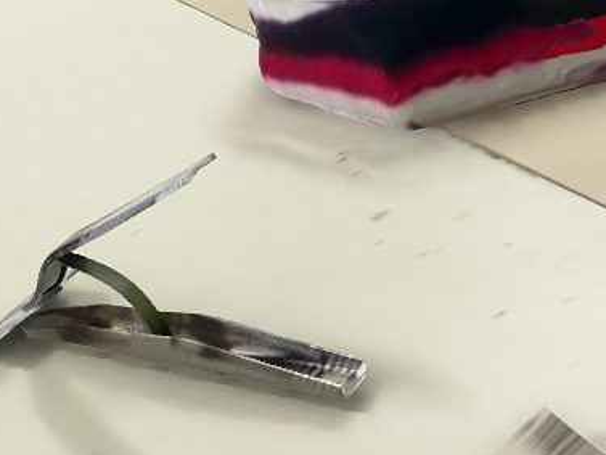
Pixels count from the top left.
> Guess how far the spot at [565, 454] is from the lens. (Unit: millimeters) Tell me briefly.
About 347 millimetres from the camera.
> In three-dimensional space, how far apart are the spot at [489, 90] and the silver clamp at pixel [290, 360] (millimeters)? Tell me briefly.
194 millimetres
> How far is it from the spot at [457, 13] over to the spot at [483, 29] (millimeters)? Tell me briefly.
Somewhere around 14 millimetres.
